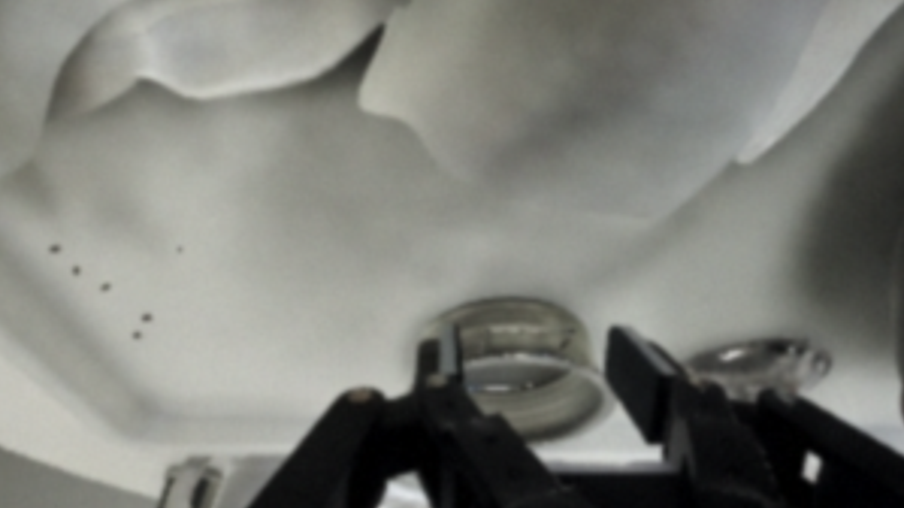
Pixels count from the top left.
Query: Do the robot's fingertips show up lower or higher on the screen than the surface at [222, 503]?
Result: higher
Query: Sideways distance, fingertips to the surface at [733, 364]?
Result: 11.5 cm to the right
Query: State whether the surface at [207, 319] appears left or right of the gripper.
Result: left
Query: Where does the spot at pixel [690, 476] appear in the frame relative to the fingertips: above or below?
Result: below
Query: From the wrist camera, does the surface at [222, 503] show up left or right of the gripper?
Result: left
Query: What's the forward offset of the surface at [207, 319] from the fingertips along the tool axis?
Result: about 5.1 cm
